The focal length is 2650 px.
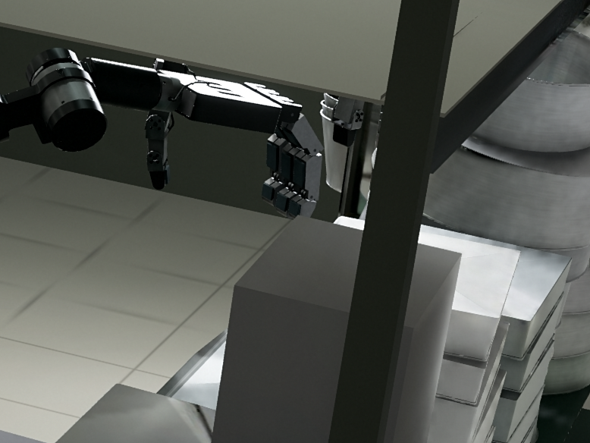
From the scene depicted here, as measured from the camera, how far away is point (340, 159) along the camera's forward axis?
3.893 metres

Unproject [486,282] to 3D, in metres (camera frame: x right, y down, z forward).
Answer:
(0.177, 0.057, 2.455)

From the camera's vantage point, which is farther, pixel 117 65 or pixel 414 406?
pixel 117 65

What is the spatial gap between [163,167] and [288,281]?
1235 millimetres

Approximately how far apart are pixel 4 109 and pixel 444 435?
0.806m

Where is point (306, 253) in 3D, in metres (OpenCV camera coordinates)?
(0.009, 0.025, 2.044)

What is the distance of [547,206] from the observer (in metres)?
2.836

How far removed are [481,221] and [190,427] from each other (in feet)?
1.980

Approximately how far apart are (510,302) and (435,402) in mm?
316

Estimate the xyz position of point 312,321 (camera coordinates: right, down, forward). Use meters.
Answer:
(0.012, 0.073, 1.936)

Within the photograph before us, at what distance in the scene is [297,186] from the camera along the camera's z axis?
3.197 metres

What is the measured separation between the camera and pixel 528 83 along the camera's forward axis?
2.824m

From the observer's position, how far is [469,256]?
2538 millimetres

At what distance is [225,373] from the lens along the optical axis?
6.451 feet

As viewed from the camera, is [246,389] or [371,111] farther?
[371,111]

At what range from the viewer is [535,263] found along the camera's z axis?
277.0cm

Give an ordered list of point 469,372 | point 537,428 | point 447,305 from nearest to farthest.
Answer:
point 447,305, point 469,372, point 537,428

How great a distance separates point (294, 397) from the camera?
76.93 inches

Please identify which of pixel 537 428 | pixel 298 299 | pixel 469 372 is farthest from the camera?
pixel 537 428

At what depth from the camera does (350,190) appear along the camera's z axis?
3.837 m

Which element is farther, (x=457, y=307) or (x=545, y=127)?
(x=545, y=127)

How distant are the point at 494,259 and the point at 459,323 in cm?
20.2

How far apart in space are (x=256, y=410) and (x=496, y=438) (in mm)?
707
